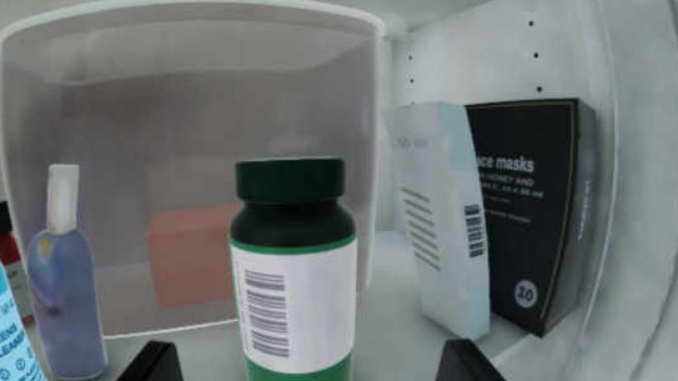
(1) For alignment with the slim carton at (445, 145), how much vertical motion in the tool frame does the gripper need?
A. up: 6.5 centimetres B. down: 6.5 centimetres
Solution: A. up: 6.5 centimetres
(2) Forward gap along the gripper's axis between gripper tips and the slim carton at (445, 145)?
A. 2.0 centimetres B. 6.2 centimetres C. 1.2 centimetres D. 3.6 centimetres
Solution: B. 6.2 centimetres
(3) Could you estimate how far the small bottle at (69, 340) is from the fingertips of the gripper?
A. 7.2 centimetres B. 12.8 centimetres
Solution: B. 12.8 centimetres
